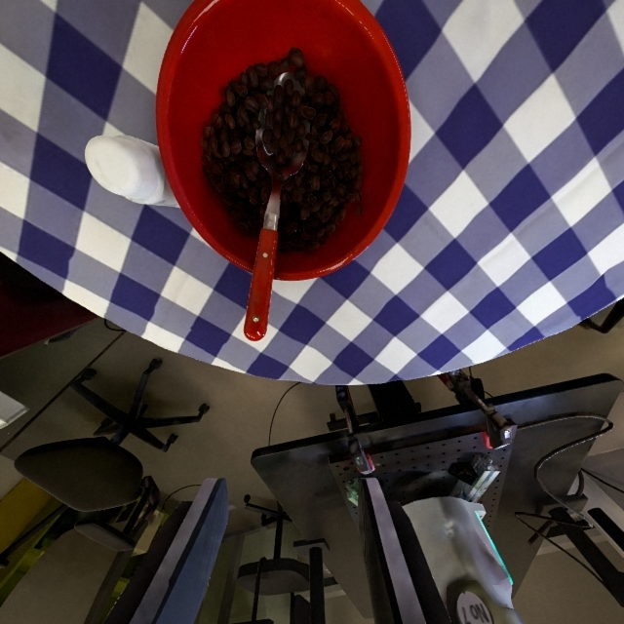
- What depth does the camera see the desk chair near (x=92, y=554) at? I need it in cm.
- 88.6 cm
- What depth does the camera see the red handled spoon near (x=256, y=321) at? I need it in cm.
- 15.7 cm
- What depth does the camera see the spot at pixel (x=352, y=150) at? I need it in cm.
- 16.8 cm
